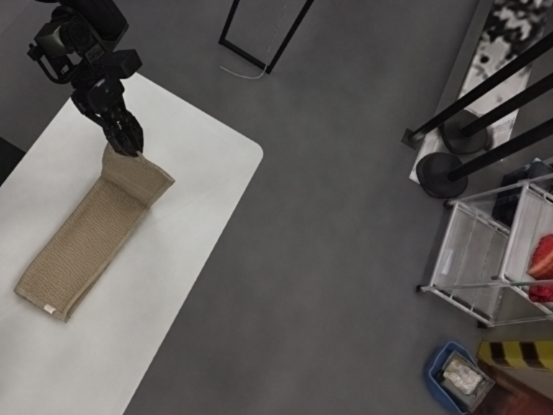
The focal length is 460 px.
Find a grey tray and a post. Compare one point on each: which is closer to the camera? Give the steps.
Grey tray: pixel (438, 377), depth ~ 221.1 cm
Post: pixel (548, 126), depth ~ 198.5 cm
Comparison: 198.5 < 221.1
Closer: post
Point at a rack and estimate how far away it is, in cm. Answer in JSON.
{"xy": [533, 222], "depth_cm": 206.5}
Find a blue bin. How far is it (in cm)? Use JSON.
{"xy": [433, 387], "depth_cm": 219.7}
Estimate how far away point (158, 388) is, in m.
1.952
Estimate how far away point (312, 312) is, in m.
2.204
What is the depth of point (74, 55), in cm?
229.4
